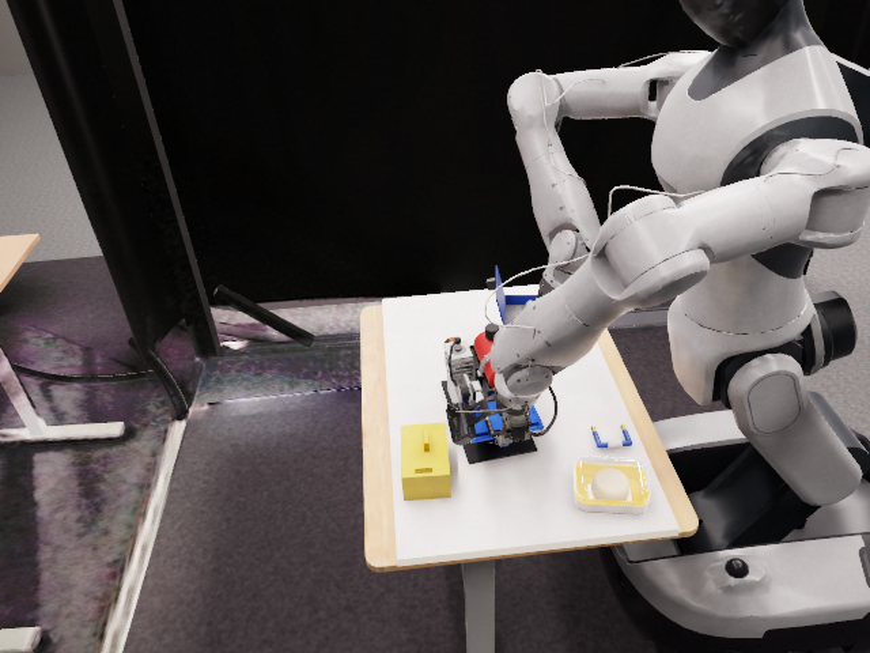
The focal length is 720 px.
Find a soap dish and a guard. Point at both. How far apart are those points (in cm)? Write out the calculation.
Soap dish: pixel (596, 508), depth ≈ 128.4 cm
Guard: pixel (424, 446), depth ≈ 133.7 cm
Offset in the image plane ≈ 32.3 cm
Depth offset = 133.7 - 128.4 = 5.3 cm
Straight-line distance = √(offset in the image plane² + depth offset²) = √(32.3² + 5.3²) = 32.7 cm
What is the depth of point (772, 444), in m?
1.42
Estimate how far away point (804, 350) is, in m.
1.36
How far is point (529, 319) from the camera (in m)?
1.01
